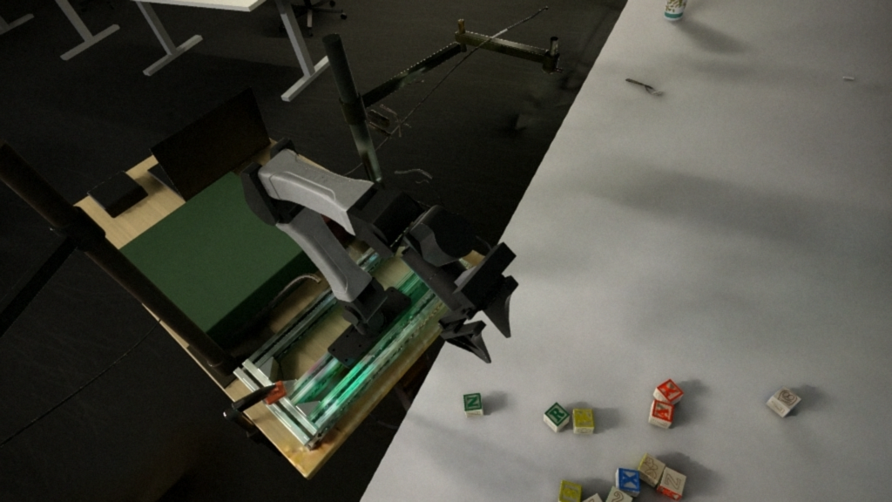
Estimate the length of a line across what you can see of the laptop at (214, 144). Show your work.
Actual size ≈ 38.3 cm
Endpoints: (158, 180), (261, 116)
Size in the image = √((261 − 158)² + (180 − 116)²) = 121 px
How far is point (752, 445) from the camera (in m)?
0.744
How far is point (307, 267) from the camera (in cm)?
116.1
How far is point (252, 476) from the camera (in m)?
1.883
